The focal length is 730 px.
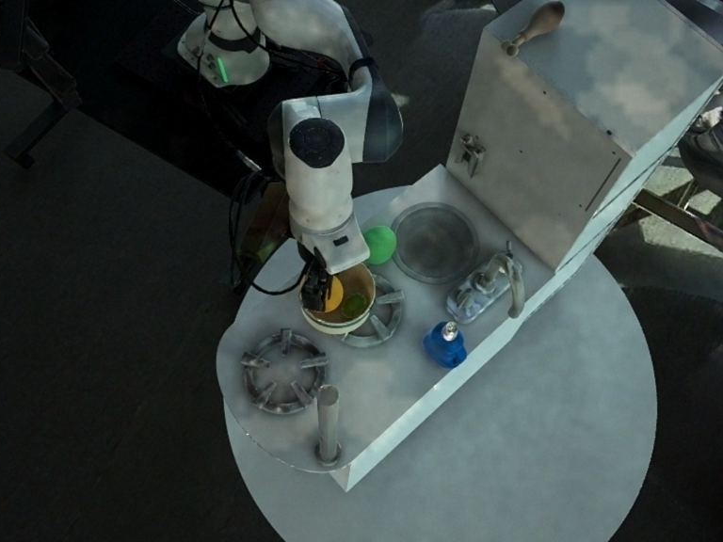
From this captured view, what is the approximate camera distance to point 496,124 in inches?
45.54

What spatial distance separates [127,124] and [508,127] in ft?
3.51

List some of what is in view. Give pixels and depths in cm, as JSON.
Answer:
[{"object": "blue bottle", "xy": [432, 348], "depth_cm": 117.7}]

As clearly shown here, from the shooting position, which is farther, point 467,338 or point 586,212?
point 467,338

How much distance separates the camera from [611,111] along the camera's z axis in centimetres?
98.5

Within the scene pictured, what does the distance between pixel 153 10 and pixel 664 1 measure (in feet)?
4.51

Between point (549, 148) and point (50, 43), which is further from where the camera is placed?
point (50, 43)

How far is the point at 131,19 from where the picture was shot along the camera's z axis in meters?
1.96

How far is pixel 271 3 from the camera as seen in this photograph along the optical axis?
1059 mm

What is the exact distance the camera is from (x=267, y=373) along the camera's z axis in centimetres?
120.7

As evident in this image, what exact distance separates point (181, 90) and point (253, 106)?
0.18 m

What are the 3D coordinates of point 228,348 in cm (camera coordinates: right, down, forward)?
(-21.8, 12.8, 122.1)

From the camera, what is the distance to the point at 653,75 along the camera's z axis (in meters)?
1.01

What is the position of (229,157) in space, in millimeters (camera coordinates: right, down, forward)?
(-321, -276, 1809)

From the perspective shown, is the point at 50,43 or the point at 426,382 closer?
the point at 426,382

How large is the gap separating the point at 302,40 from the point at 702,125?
70.16 inches

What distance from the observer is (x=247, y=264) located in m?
1.02

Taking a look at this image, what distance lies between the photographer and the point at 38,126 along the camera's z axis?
2.64 metres
